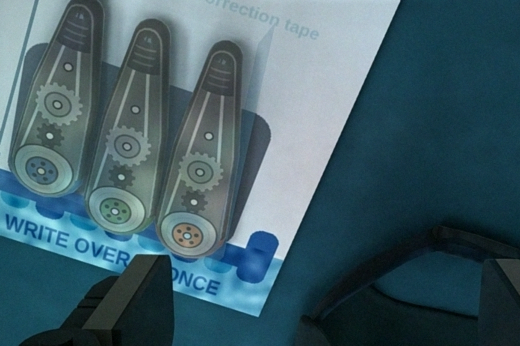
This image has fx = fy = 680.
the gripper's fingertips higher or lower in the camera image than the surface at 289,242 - lower
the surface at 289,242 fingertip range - 10.9 centimetres
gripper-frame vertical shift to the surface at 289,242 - down by 2.7 centimetres
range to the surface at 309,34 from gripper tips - 9.9 centimetres
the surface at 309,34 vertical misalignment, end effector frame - up by 5.2 centimetres
